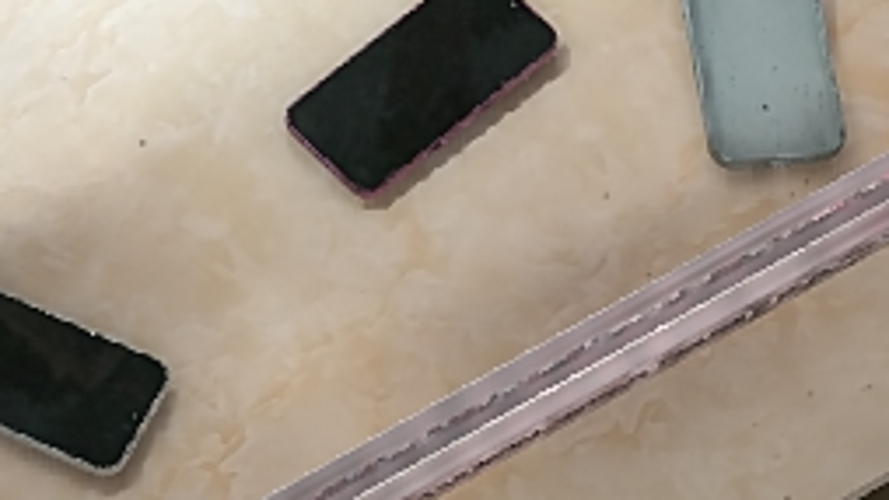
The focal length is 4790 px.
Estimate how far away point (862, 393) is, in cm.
250.3
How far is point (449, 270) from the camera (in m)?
2.529
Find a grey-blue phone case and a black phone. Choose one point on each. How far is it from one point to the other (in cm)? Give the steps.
Grey-blue phone case: pixel (754, 78), depth ≈ 259.1 cm
Black phone: pixel (463, 26), depth ≈ 259.2 cm
Difference across the image ≈ 16.0 cm
Depth difference = 259.2 - 259.1 = 0.1 cm
Distance = sqrt(difference across the image^2 + depth difference^2) = sqrt(16.0^2 + 0.1^2) = 16.0 cm
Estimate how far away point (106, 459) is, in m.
2.455
